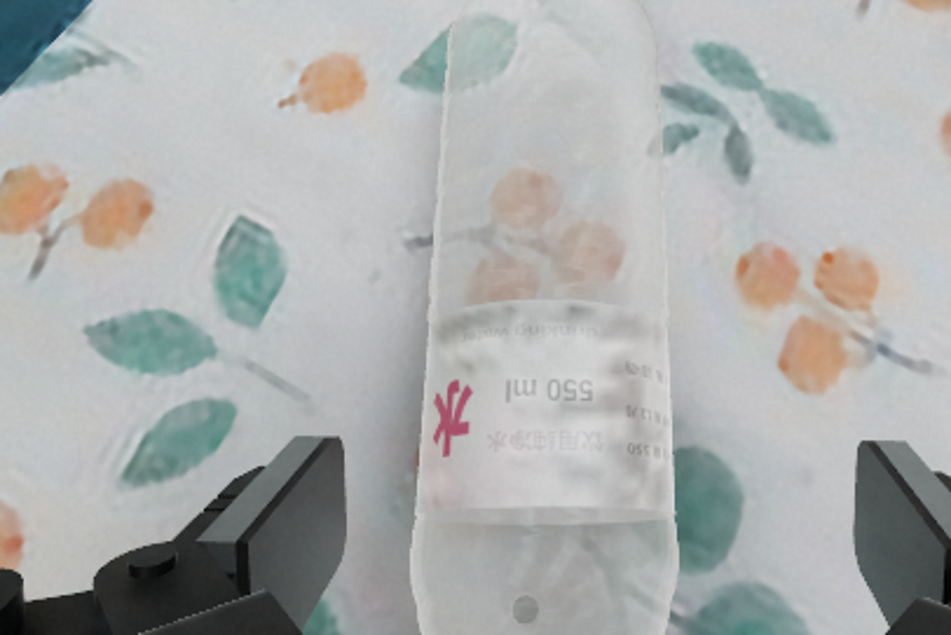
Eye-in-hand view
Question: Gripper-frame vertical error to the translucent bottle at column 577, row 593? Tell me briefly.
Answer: About 1.3 inches down.

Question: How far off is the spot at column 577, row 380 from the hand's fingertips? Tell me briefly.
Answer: Estimated at 1.5 inches.

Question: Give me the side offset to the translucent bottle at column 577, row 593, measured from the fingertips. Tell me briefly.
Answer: Roughly 0.2 inches to the left.

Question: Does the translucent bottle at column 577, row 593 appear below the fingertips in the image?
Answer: Yes.

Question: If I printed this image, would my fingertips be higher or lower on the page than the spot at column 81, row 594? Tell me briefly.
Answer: The fingertips are higher in the image.

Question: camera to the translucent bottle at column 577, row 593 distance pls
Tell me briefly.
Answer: It's 6.6 inches away.

